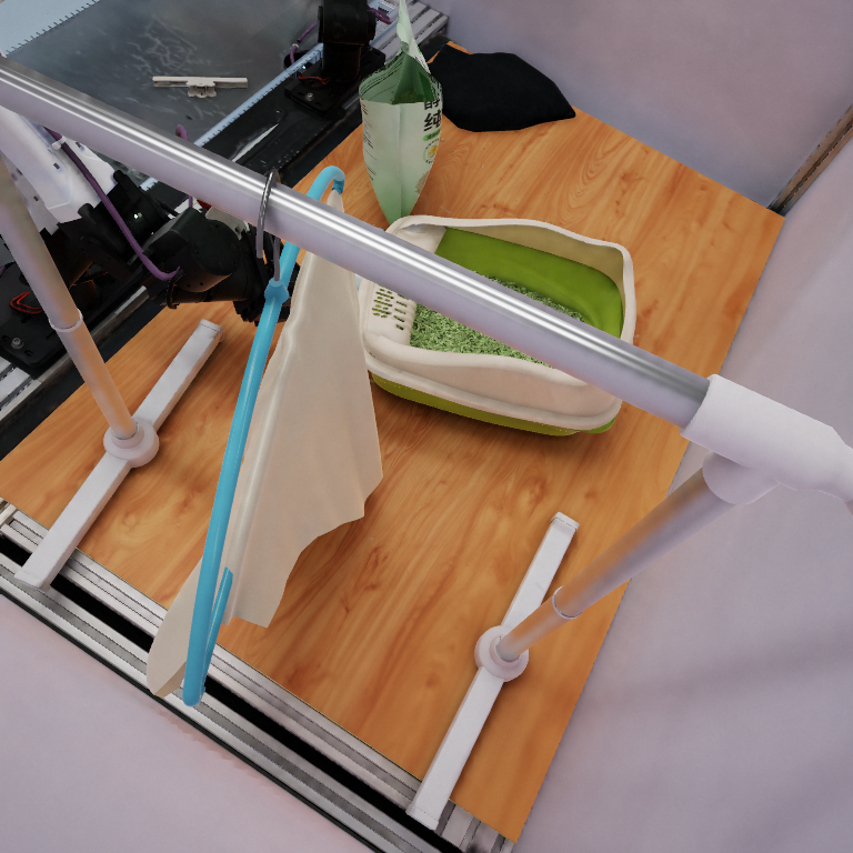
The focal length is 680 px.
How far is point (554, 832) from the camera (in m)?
0.62
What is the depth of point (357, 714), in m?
0.72
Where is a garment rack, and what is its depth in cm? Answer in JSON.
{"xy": [746, 462], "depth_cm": 28.8}
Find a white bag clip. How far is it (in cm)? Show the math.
Position in the image: (208, 88)
Opposite edges: (168, 87), (247, 87)
Size in pixels = 247 - 168 = 79 px
Actual size ≈ 12.5 cm
Distance = focal length × actual size / size in pixels = 680 × 12.5 / 79 = 107.6 cm
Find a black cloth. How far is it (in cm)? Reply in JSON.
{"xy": [475, 94], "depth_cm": 121.5}
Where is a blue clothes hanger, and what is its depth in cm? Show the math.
Position in the image: (194, 680)
Opposite edges: (189, 707), (281, 253)
Size in pixels = √((281 - 189)² + (707 - 253)²) = 463 px
Actual size ≈ 25.0 cm
Distance = focal length × actual size / size in pixels = 680 × 25.0 / 463 = 36.7 cm
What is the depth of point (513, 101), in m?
1.22
